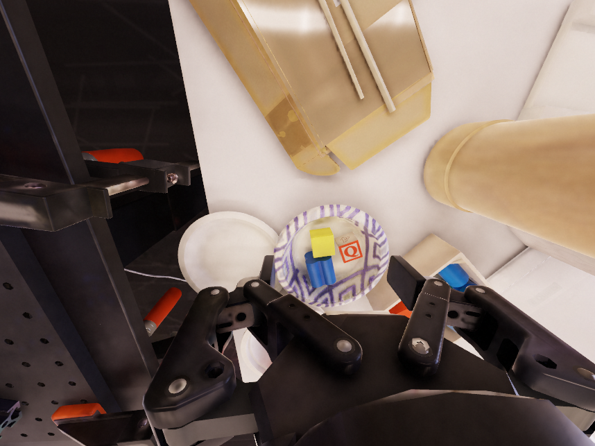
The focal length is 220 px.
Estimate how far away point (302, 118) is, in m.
0.212
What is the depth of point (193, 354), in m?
0.073
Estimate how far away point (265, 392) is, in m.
0.064
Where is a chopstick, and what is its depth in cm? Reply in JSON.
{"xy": [380, 82], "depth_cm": 19.8}
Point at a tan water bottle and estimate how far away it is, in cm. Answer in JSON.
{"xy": [520, 174], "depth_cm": 16.3}
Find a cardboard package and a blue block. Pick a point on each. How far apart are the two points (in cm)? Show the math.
Cardboard package: at (272, 31), depth ≈ 18.3 cm
Blue block: at (326, 273), depth ≈ 29.6 cm
Gap in the image plane ≈ 22.2 cm
Depth gap = 29.6 - 18.3 = 11.3 cm
Straight-line distance = √(gap in the image plane² + depth gap²) = √(22.2² + 11.3²) = 24.9 cm
